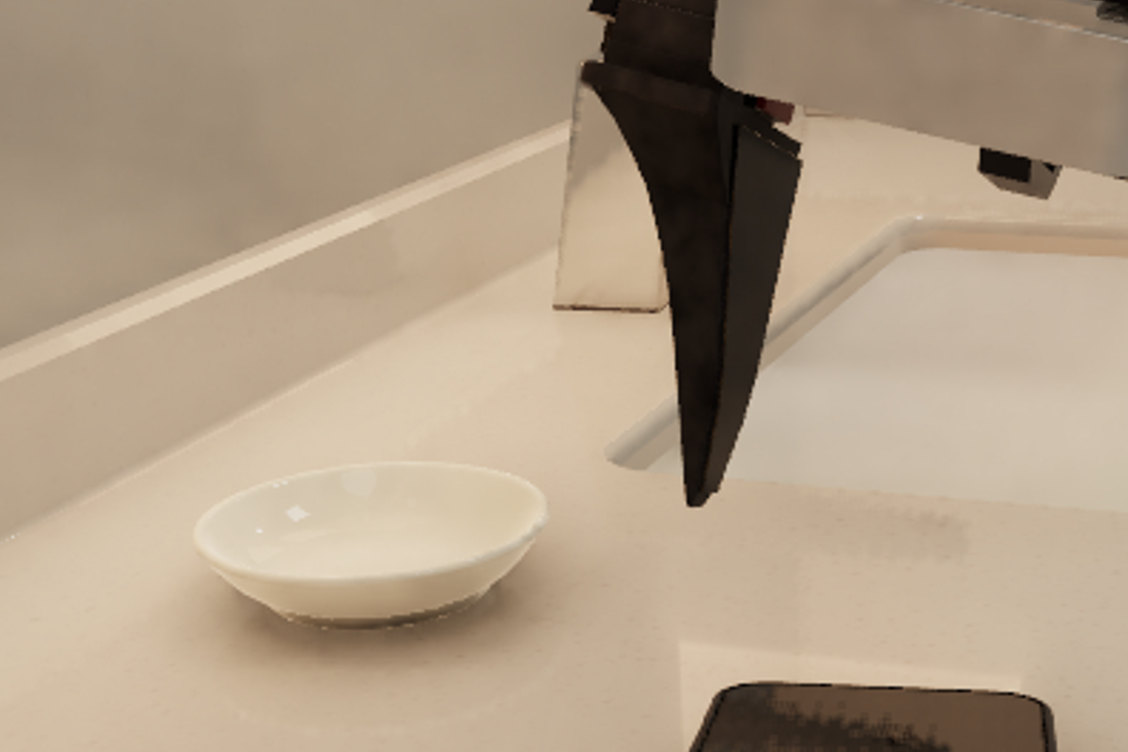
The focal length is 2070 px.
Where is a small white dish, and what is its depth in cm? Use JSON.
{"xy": [283, 554], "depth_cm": 60.9}
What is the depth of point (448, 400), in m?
0.78
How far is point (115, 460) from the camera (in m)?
0.69
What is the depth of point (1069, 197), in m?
1.11
